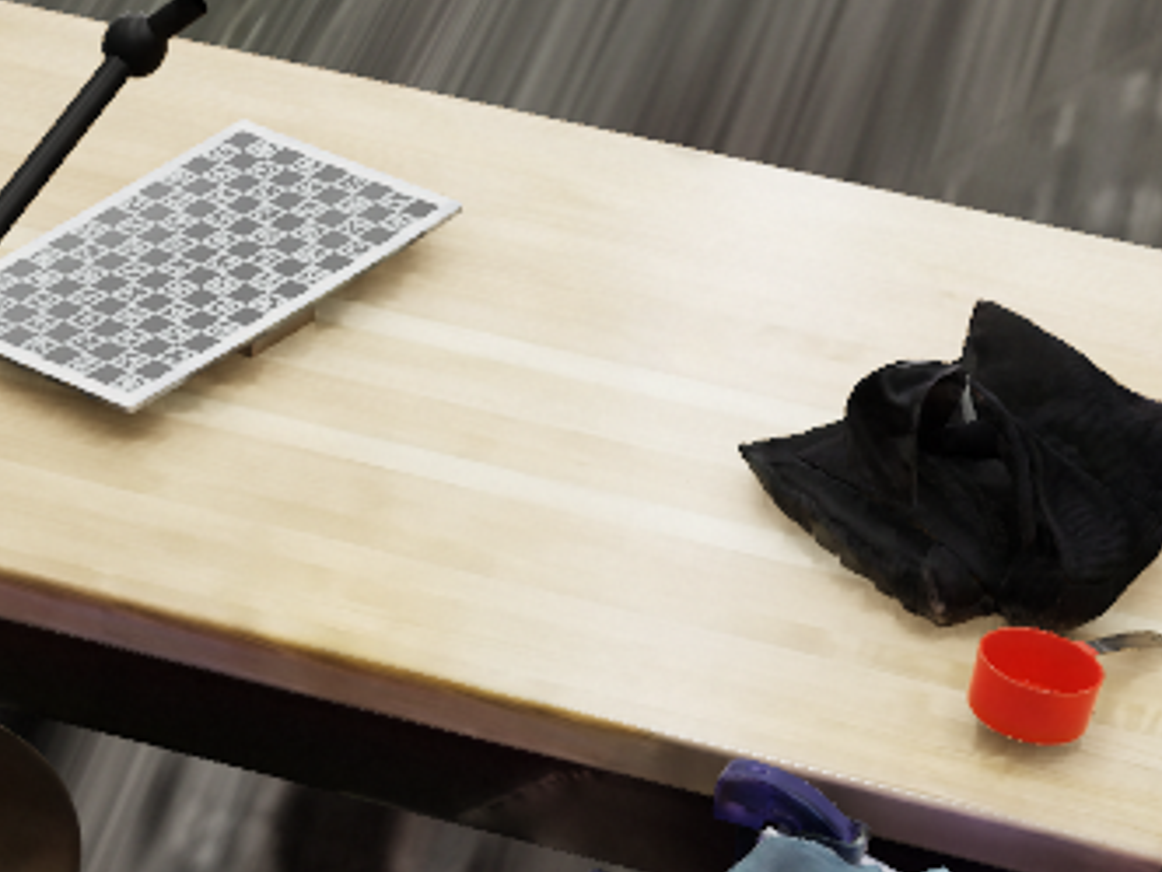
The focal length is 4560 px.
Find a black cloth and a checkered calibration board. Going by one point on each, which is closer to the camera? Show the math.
Black cloth: at (911, 474), depth ≈ 266.6 cm
Checkered calibration board: at (288, 204), depth ≈ 296.4 cm
Comparison: 266.6 < 296.4
Closer: black cloth
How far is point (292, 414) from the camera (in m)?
2.81
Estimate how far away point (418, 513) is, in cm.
273.0
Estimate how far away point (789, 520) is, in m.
2.73
